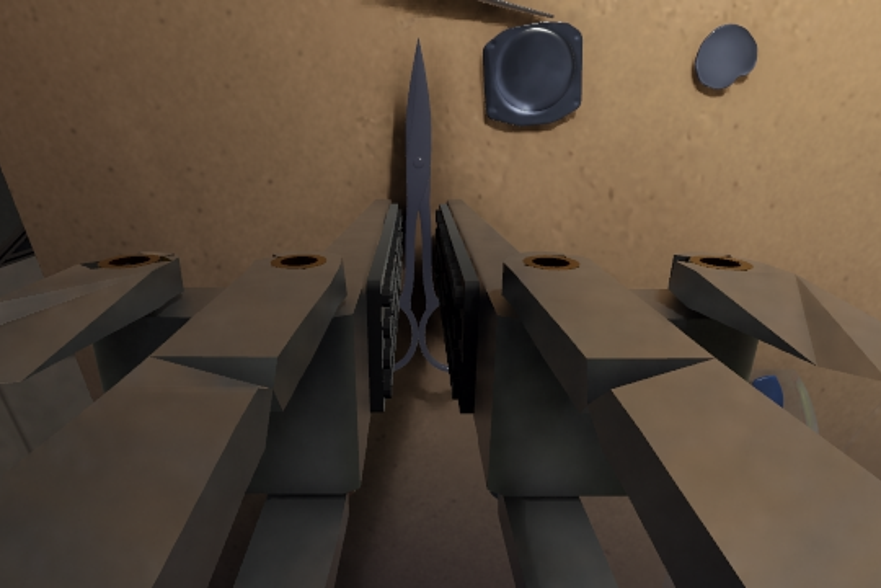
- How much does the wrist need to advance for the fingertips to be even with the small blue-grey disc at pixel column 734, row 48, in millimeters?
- roughly 9 mm
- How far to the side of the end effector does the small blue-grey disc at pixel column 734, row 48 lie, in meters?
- right 0.082 m
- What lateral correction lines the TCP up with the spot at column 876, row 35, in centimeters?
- right 11.9 cm
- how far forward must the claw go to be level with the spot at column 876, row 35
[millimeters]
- roughly 11 mm
